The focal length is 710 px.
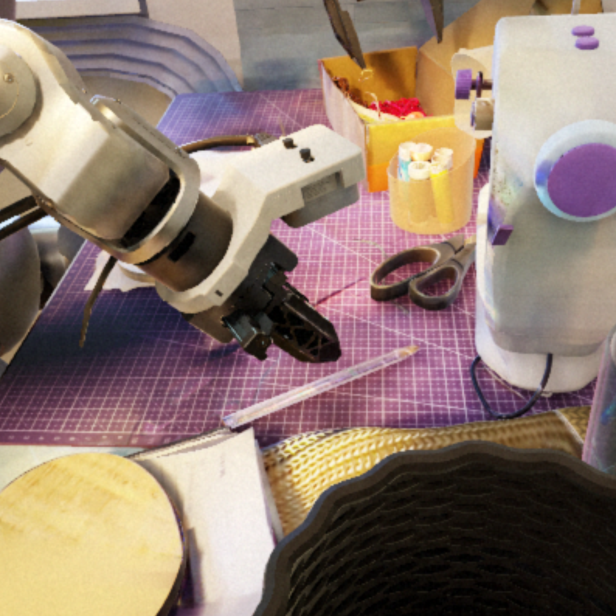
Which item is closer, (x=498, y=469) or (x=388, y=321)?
(x=498, y=469)

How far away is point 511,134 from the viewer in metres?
0.38

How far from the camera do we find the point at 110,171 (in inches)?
11.66

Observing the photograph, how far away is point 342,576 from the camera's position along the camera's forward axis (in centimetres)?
27.6

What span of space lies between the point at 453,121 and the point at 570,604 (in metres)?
0.45

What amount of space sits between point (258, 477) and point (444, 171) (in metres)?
0.31

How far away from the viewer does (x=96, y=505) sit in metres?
0.36

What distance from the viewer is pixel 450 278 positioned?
21.28 inches

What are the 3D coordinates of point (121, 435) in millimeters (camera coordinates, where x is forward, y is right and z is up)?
(435, -115, -79)

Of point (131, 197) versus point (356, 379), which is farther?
point (356, 379)

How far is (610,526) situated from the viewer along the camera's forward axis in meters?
0.26

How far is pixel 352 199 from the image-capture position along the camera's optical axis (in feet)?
1.19

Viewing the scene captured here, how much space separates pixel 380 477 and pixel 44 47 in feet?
0.71

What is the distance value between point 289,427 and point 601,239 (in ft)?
0.68

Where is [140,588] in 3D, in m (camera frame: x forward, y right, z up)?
(0.320, -0.077, -0.129)

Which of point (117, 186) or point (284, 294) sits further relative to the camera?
point (284, 294)

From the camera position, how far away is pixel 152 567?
1.079ft
